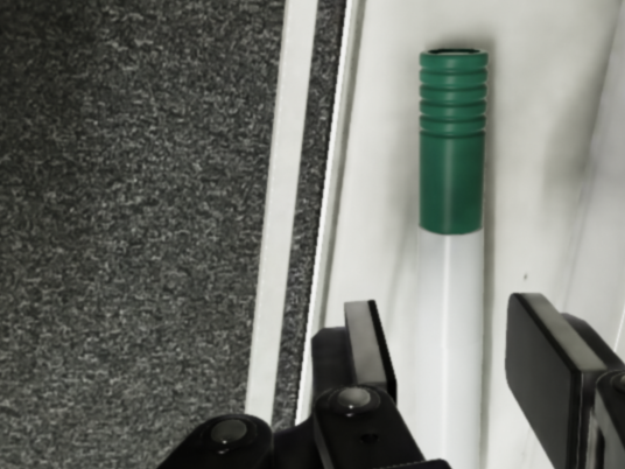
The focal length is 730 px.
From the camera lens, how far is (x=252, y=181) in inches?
34.08

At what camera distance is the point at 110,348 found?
2.942 feet

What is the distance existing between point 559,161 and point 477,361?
5.8cm

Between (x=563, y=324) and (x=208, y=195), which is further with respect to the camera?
(x=208, y=195)

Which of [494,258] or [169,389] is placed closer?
[494,258]

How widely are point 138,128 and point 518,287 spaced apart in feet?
2.218

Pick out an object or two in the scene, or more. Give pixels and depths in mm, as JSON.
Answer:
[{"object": "marker", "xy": [446, 398], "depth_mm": 188}]

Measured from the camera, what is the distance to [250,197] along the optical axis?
0.872m

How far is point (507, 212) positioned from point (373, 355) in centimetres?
8.3

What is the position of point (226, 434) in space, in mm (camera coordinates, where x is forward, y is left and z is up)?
(103, 12, -27)

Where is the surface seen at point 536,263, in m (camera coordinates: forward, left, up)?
(0.202, -0.063, -0.008)

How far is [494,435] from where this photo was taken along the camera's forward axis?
219mm

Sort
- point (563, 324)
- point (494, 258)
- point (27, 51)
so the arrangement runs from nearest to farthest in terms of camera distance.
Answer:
1. point (563, 324)
2. point (494, 258)
3. point (27, 51)

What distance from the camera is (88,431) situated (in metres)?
0.927

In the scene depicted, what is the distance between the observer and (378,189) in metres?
0.182

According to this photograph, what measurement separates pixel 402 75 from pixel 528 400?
0.080m

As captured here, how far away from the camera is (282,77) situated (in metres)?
0.618

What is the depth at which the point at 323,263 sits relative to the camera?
7.10 inches
